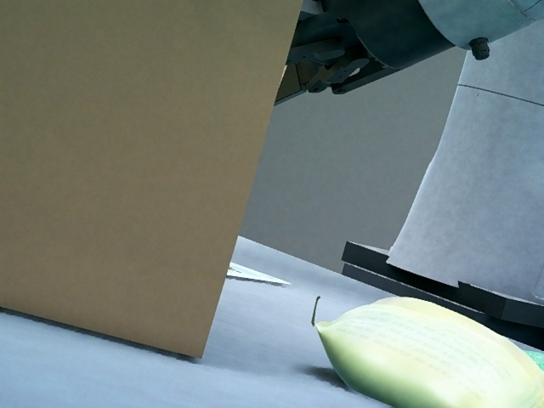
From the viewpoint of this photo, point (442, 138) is 4 ft away.
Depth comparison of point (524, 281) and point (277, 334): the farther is point (524, 281).
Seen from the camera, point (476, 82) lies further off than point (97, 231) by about 2 ft.
